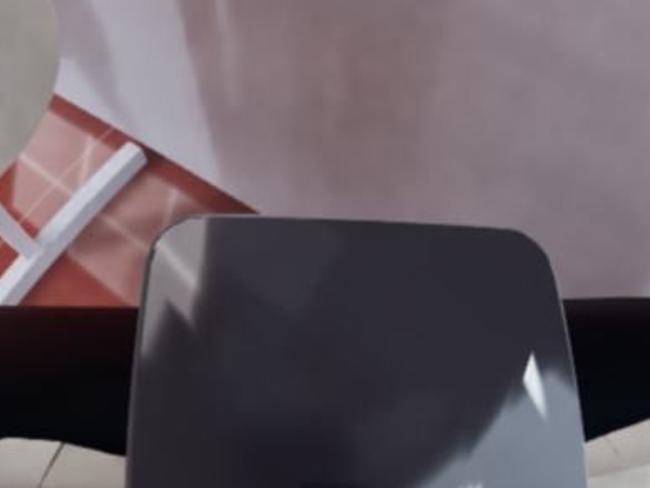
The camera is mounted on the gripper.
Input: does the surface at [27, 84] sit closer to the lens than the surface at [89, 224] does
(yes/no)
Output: yes
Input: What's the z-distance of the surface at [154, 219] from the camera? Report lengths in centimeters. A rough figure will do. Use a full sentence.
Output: Along the camera's viewing axis, the surface at [154, 219] is 60 cm out.
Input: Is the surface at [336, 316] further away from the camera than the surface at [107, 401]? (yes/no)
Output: no
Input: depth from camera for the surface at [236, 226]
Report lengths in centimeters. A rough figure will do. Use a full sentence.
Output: Relative to the camera, the surface at [236, 226] sits at a depth of 8 cm.
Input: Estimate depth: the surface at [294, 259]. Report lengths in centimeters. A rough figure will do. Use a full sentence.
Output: Judging by eye, the surface at [294, 259] is 8 cm from the camera.
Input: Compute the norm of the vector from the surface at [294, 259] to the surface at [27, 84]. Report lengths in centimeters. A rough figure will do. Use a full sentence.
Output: A straight line from the surface at [294, 259] to the surface at [27, 84] would be 14 cm long.
